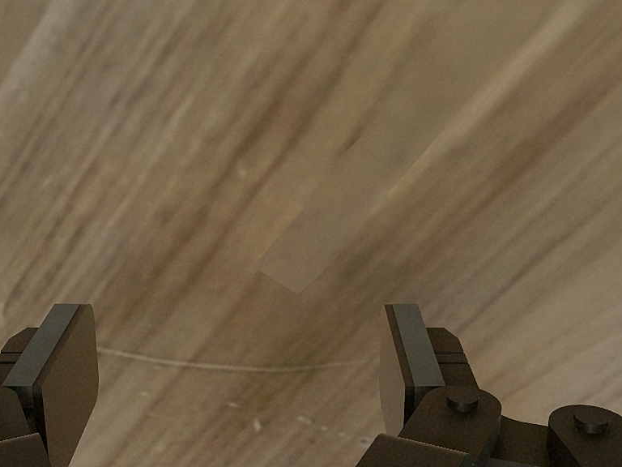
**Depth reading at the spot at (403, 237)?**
28.0cm from the camera.

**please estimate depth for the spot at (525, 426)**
14.5cm, roughly.

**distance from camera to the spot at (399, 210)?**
Maybe 27.5cm.

